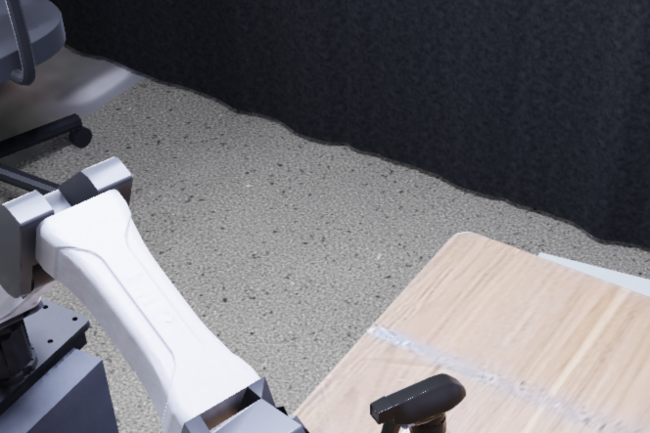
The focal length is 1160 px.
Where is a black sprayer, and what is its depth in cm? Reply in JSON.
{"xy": [420, 417], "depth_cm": 96.7}
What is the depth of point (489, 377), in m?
1.234
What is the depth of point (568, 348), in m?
1.271
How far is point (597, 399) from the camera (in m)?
1.216
